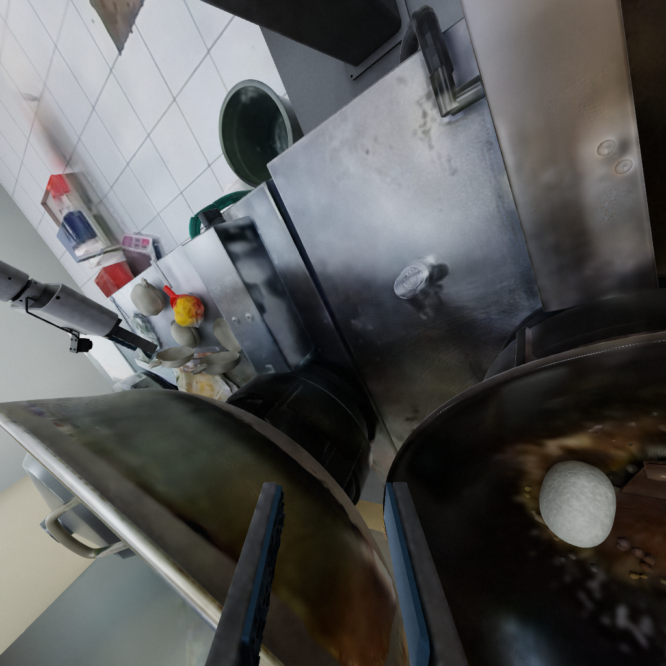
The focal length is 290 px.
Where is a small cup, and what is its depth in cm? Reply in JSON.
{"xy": [409, 280], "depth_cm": 36.8}
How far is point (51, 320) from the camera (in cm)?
48.0
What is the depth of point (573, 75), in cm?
18.5
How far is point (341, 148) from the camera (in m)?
0.334
